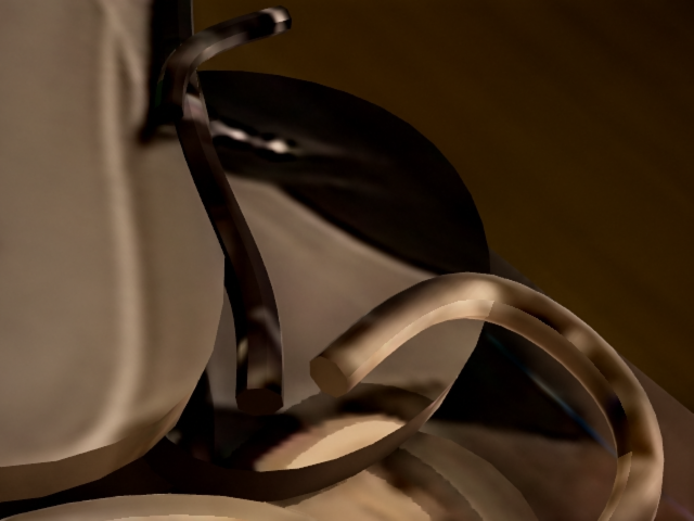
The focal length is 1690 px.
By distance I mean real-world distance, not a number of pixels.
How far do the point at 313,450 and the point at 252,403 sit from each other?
0.03m

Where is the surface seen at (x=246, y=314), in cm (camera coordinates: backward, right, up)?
(-31.1, -1.9, -1.0)

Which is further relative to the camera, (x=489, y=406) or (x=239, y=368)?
(x=489, y=406)

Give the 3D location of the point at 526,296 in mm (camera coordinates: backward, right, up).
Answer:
(-323, 34, -7)

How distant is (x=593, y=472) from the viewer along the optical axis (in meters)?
0.40

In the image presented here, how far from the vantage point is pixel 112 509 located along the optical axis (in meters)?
0.28

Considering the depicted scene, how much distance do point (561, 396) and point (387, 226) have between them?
2.80 inches

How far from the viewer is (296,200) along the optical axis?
36.6cm

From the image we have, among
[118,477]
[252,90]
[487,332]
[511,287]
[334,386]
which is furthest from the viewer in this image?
[487,332]

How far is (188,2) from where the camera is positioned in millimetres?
360

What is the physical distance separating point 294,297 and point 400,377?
27mm

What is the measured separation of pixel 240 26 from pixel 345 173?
1.69 inches

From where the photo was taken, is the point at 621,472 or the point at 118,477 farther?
the point at 118,477

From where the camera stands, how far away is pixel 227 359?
0.33m

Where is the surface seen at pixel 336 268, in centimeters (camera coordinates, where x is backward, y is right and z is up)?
(-35.7, -0.2, -0.2)

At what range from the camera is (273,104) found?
38.2 centimetres

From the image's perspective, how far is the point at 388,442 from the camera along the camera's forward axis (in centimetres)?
33.8

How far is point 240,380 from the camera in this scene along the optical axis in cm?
30.4

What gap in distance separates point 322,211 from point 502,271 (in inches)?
3.25

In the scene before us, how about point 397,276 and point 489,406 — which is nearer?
point 397,276

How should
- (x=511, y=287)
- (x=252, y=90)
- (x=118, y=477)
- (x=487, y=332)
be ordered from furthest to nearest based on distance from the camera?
(x=487, y=332) → (x=252, y=90) → (x=118, y=477) → (x=511, y=287)

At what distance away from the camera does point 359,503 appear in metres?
0.34
